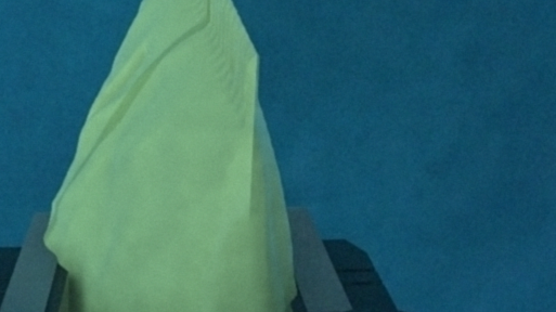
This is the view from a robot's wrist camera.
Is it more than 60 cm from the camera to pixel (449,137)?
No
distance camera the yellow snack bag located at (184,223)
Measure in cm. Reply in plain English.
About 10.6 cm from the camera.
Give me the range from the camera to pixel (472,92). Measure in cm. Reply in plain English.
23.3 cm.
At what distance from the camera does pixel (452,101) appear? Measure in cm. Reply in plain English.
It's roughly 23.5 cm from the lens.
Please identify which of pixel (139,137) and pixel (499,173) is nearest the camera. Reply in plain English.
The closer one is pixel (139,137).
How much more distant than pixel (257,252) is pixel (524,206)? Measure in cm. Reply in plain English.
Roughly 13.5 cm.
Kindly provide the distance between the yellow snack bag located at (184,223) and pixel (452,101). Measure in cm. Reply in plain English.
Looks like 13.8 cm.
